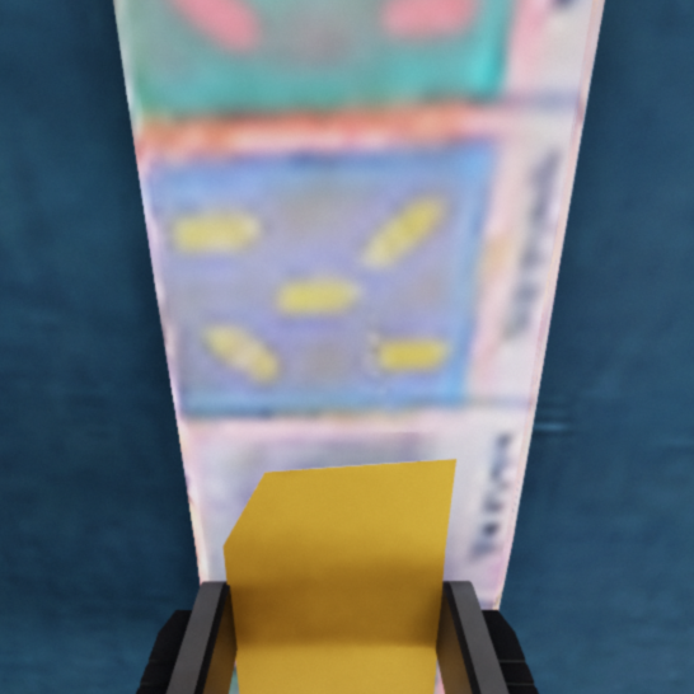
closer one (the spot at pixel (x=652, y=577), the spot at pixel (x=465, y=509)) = The spot at pixel (x=465, y=509)
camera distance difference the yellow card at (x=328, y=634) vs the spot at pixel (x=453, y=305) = 24 mm
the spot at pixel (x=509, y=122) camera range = 73 mm
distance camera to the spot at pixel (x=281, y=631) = 108 mm
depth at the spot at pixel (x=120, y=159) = 102 mm
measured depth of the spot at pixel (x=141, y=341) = 121 mm
